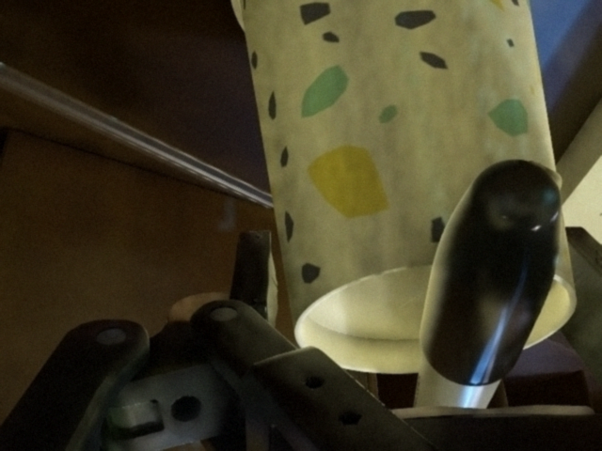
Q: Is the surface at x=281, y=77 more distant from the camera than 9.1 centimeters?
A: yes
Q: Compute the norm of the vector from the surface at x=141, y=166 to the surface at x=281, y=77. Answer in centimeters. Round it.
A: ~14 centimeters
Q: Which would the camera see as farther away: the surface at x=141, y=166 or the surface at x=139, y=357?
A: the surface at x=141, y=166
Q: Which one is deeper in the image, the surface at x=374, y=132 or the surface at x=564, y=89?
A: the surface at x=564, y=89
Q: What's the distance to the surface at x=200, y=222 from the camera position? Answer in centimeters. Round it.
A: ~29 centimeters
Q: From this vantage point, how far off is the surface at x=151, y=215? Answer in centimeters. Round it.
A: ~28 centimeters
